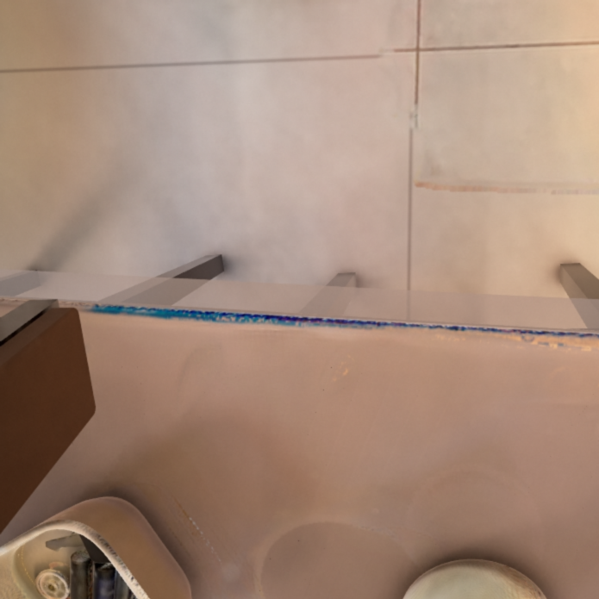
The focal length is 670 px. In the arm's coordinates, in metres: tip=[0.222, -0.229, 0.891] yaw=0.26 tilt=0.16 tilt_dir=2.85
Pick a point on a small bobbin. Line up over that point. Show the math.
Small bobbin: pixel (58, 579)
Going straight down, the gripper lands at: (448, 154)
Offset right in the image ≈ -0.171 m
Offset up in the image ≈ -0.169 m
Image right, in the arm's axes = (cos(yaw), sin(yaw)) = (cos(0.26), sin(0.26)) = (0.966, 0.257)
Image up, in the arm's axes = (-sin(yaw), cos(yaw)) = (-0.257, 0.966)
Move = offset right * image right + offset up * image up = -0.171 * (0.966, 0.257) + (-0.169) * (-0.257, 0.966) = (-0.122, -0.207) m
New position = tip + move = (0.222, -0.229) + (-0.122, -0.207) = (0.100, -0.436) m
Length of the move = sqrt((-0.122)^2 + (-0.207)^2) = 0.240 m
Already lined up (within 0.02 m)? 0.240 >= 0.02, so no
